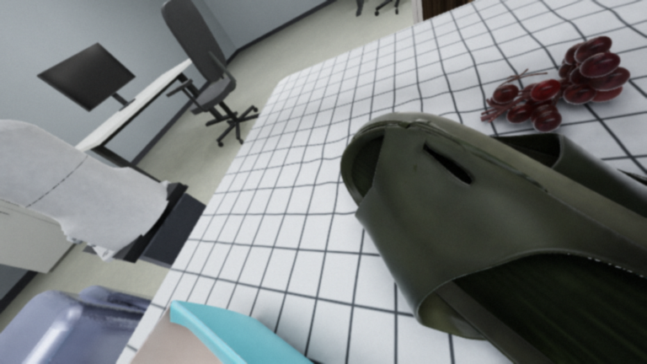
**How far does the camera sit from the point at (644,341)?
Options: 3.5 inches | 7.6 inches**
3.5 inches

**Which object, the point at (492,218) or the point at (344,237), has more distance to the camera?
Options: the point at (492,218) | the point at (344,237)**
the point at (344,237)

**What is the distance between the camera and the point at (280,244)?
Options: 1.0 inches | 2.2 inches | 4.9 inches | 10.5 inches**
10.5 inches

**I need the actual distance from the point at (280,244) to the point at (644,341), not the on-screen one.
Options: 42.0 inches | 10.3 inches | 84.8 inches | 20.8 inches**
10.3 inches

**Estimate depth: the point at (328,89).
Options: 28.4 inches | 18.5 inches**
18.5 inches

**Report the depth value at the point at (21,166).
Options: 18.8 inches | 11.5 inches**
11.5 inches

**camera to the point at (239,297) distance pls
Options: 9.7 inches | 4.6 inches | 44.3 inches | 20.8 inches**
9.7 inches

